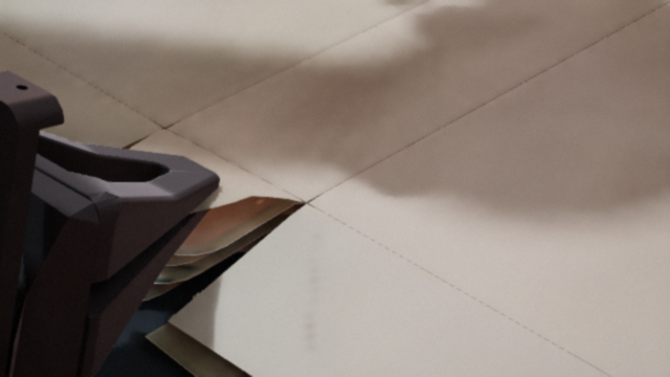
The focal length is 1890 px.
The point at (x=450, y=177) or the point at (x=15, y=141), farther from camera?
the point at (x=450, y=177)
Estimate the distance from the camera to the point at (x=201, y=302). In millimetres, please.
474 millimeters
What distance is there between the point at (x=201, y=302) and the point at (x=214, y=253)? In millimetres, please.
47 millimeters
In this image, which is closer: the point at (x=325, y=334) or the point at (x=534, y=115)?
the point at (x=325, y=334)
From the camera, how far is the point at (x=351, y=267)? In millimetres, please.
478 millimeters
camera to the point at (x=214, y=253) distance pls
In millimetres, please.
520 millimeters
